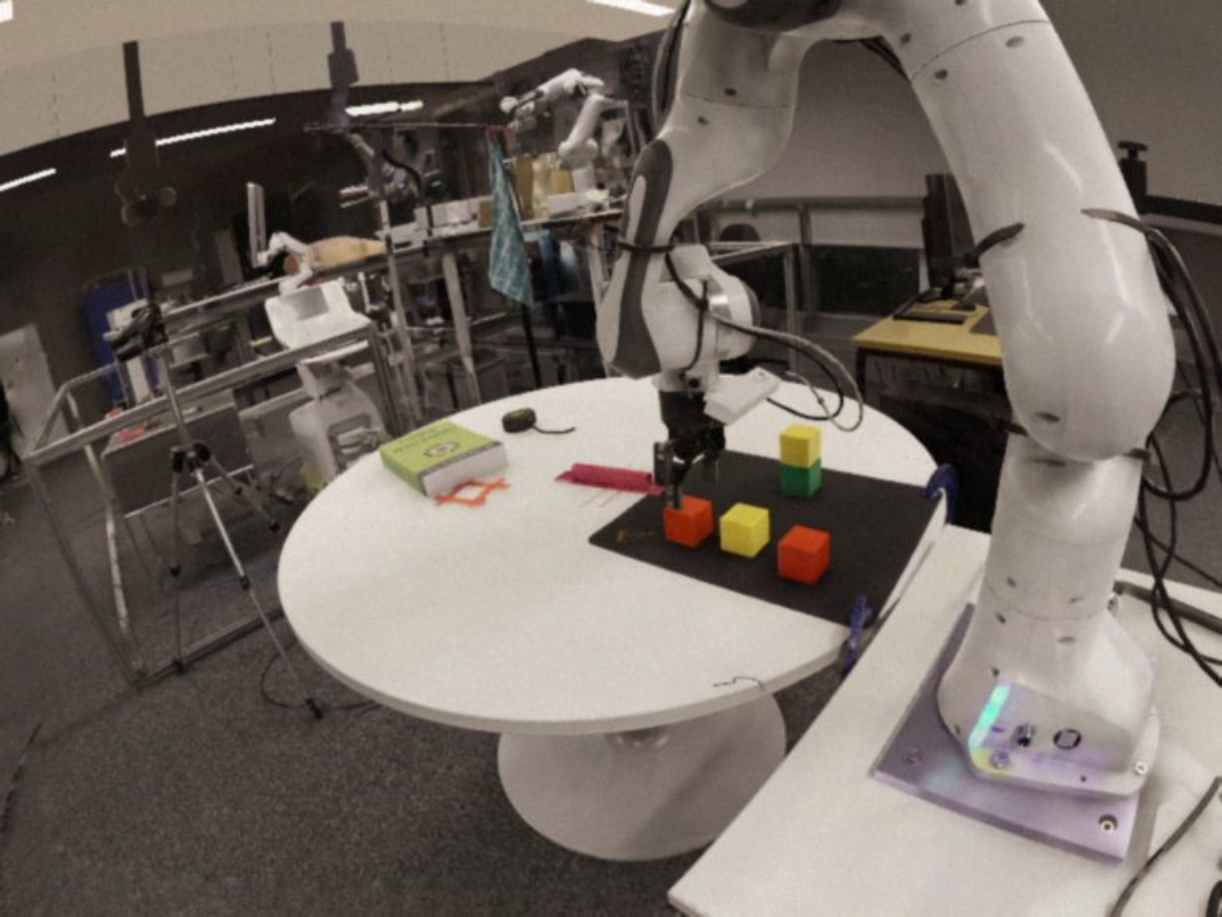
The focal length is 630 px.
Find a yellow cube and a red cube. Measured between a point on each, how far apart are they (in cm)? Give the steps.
Yellow cube: pixel (740, 538), depth ≈ 80.5 cm
Red cube: pixel (793, 564), depth ≈ 73.6 cm
Offset in the image plane ≈ 5.8 cm
Depth offset = 80.5 - 73.6 = 6.9 cm
Distance = √(offset in the image plane² + depth offset²) = √(5.8² + 6.9²) = 9.0 cm
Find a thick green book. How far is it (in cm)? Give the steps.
Location: (436, 456)
Opposite edges: (396, 475), (486, 437)
Span in pixels = √((486 - 396)² + (475 - 437)²) = 98 px
True span ≈ 19.9 cm
Depth = focal length × true span / span in pixels = 630 × 19.9 / 98 = 127.9 cm
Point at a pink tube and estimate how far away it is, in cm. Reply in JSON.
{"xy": [603, 481], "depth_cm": 107.3}
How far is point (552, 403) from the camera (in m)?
1.535
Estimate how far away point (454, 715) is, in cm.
61.3
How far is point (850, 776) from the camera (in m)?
0.448
